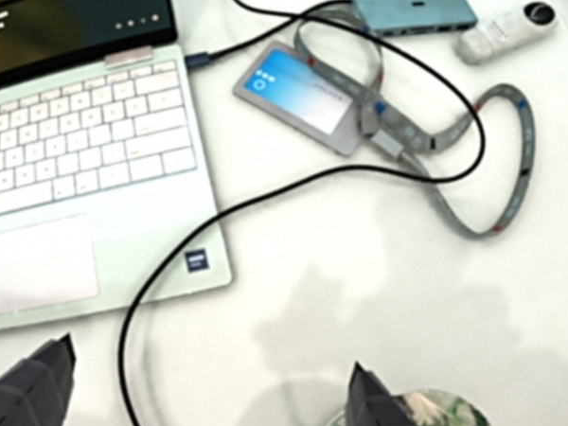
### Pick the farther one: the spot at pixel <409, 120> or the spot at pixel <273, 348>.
For the spot at pixel <409, 120> versus the spot at pixel <273, 348>, the deeper object is the spot at pixel <409, 120>.

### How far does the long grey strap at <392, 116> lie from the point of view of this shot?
Measured from the camera, the long grey strap at <392, 116> is 34.6 cm away.

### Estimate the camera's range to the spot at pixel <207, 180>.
Measured from the camera, the spot at pixel <207, 180> is 32.1 cm away.

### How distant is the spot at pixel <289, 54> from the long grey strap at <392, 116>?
From the long grey strap at <392, 116> to the spot at pixel <289, 54> it is 10.4 cm.

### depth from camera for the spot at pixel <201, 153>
The camera is separated from the spot at pixel <201, 153> by 32.7 cm.

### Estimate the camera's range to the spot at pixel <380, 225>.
The spot at pixel <380, 225> has a depth from the camera of 32.9 cm.

